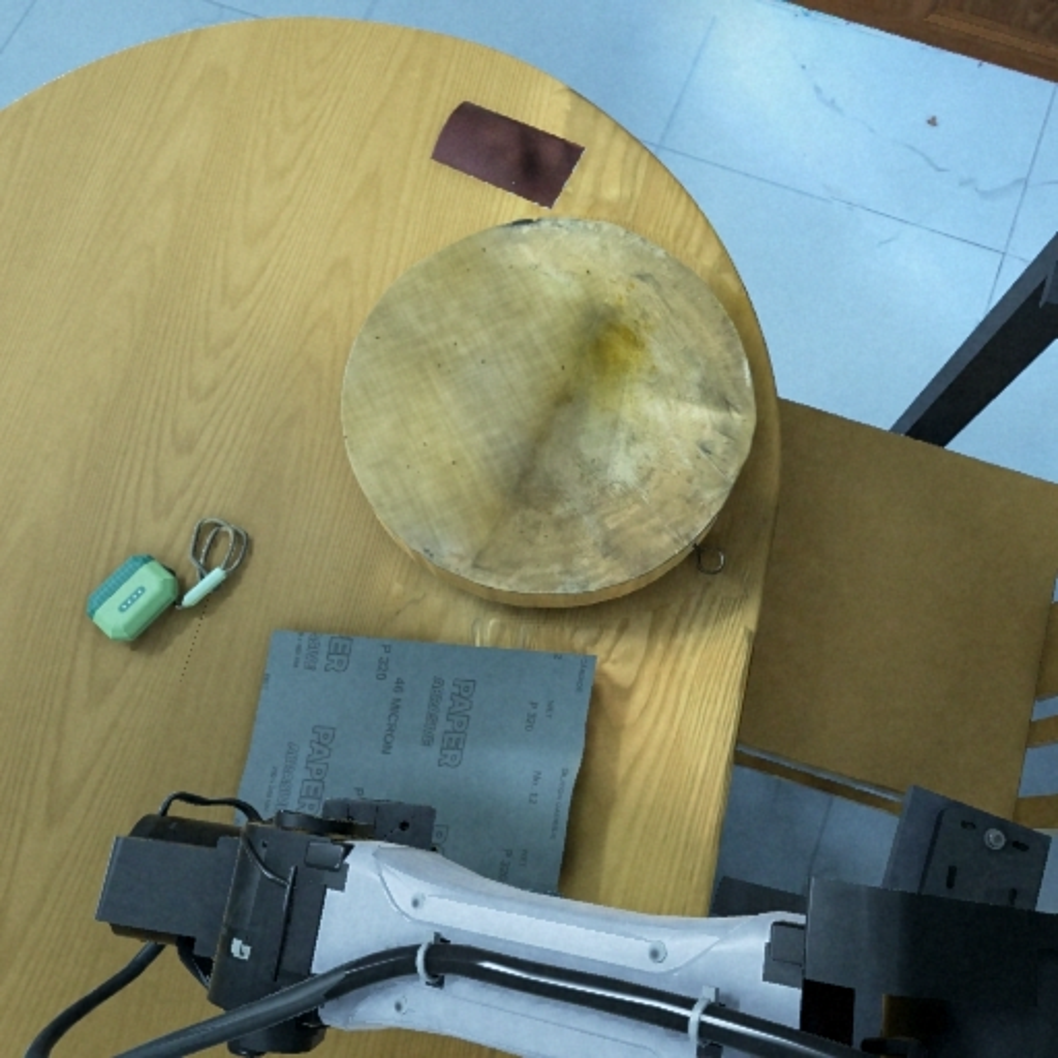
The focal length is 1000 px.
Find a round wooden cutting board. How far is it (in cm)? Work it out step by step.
Location: (596, 459)
Edge pixels: (349, 460), (747, 365)
Span in the image = √((747 − 349)² + (460 − 365)²) = 409 px
Actual span ≈ 30.2 cm
Distance from the camera = focal length × actual span / span in the image = 1000 × 30.2 / 409 = 73.8 cm
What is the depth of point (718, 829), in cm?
69.5
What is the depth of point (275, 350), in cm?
80.8
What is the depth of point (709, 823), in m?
0.70
